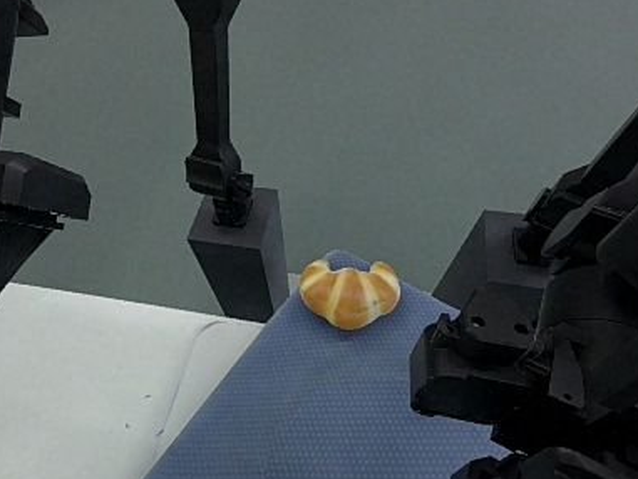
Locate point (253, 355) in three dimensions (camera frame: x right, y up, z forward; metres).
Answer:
(-0.071, -0.120, 0.357)

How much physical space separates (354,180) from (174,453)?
1.461 metres

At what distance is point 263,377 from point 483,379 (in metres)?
0.221

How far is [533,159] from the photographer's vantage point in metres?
1.737

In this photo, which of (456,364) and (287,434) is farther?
(287,434)

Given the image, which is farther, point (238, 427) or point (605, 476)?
point (238, 427)

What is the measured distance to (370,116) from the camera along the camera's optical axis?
191.3cm

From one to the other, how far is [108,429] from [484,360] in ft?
1.246

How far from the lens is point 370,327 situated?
375mm

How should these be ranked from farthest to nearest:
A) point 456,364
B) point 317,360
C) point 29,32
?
1. point 317,360
2. point 29,32
3. point 456,364

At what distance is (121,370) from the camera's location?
385 mm

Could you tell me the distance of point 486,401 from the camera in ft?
0.636

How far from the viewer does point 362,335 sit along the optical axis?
0.369 metres

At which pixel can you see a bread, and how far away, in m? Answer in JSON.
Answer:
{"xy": [372, 298], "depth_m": 0.358}

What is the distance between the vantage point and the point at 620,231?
8.23 inches

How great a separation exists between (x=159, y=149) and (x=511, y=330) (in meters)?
1.911

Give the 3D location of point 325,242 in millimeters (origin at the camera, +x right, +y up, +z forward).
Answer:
(4, -18, 1475)

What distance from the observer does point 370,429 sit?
31.7 centimetres
